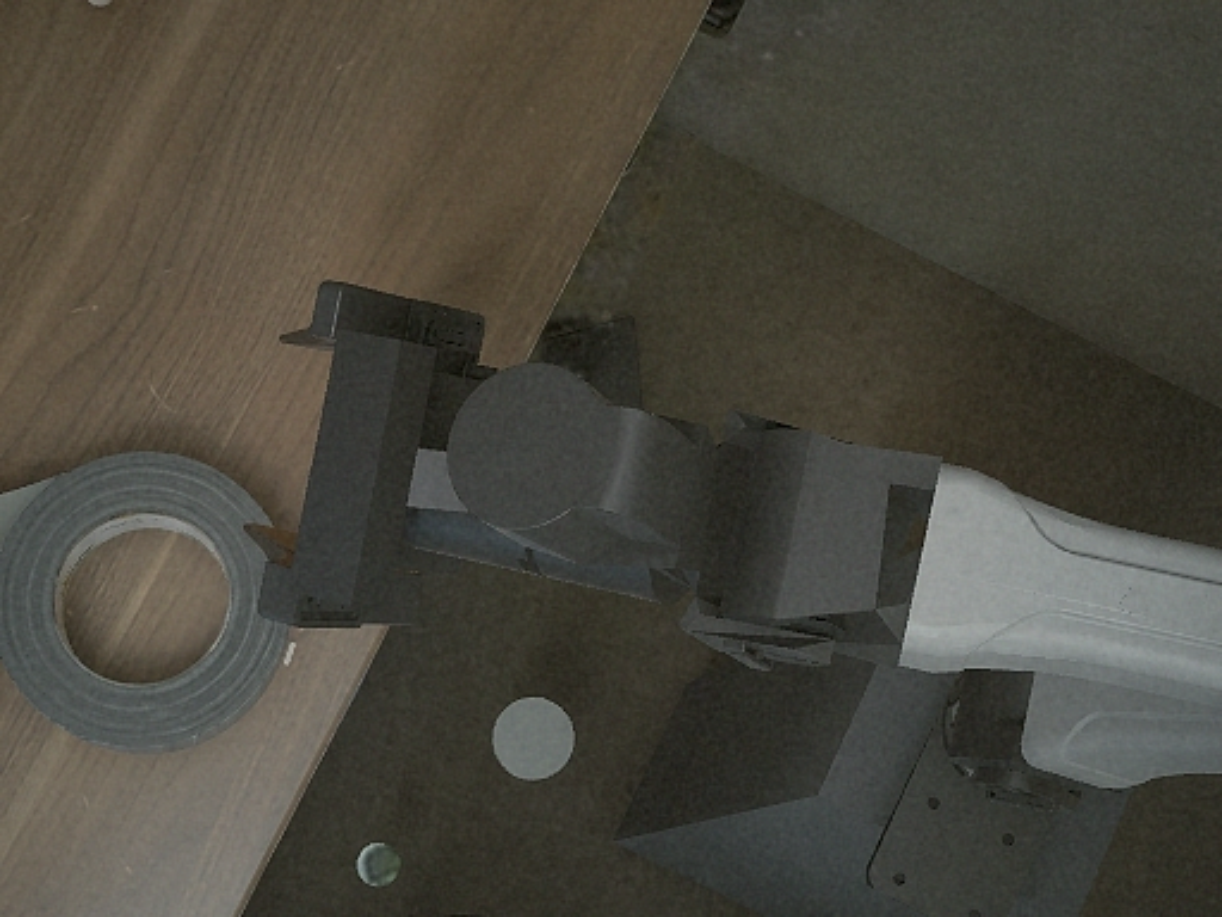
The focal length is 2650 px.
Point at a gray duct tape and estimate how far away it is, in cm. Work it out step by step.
Location: (39, 581)
Opposite edges: (145, 451), (145, 754)
Apparent span = 754 - 451 = 303 px
True span ≈ 13.8 cm
Distance = focal length × true span / apparent span = 2650 × 13.8 / 303 = 120.7 cm
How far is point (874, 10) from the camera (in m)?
1.846
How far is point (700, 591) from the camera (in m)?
0.915
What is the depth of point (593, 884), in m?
2.123
